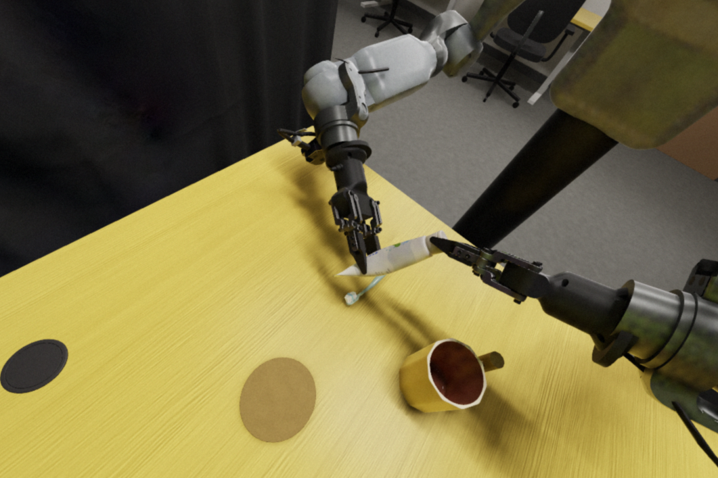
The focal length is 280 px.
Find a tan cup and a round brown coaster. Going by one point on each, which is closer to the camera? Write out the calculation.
Tan cup: at (438, 387), depth: about 43.2 cm
Round brown coaster: at (285, 403), depth: about 37.6 cm
Compare the depths: 37.6 < 43.2
Closer: round brown coaster
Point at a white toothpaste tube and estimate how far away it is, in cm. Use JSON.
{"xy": [413, 247], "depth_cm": 36.0}
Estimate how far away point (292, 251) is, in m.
0.512
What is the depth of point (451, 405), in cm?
33.4
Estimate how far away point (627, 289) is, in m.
0.248
